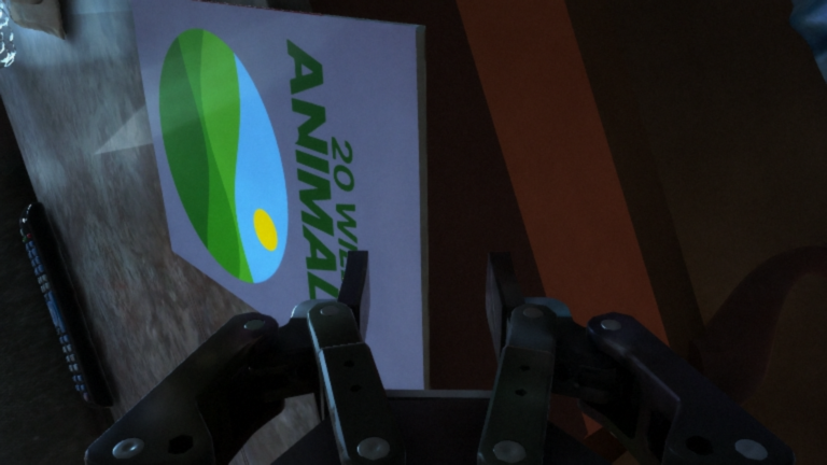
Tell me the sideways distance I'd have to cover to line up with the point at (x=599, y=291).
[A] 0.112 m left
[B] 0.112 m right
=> B
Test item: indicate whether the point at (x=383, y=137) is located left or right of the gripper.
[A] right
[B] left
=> B
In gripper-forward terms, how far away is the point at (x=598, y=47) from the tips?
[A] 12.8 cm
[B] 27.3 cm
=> B
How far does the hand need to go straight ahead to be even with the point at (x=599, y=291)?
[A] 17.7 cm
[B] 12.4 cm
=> A
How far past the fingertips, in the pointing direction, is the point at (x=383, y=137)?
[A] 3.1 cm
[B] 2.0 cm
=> A
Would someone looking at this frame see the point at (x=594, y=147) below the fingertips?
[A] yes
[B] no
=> B
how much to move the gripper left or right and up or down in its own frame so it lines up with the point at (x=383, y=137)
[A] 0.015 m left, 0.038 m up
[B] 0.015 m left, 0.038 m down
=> A
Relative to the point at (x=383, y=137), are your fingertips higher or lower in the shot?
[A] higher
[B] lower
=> B
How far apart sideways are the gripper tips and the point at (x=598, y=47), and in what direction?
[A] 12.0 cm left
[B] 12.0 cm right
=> B
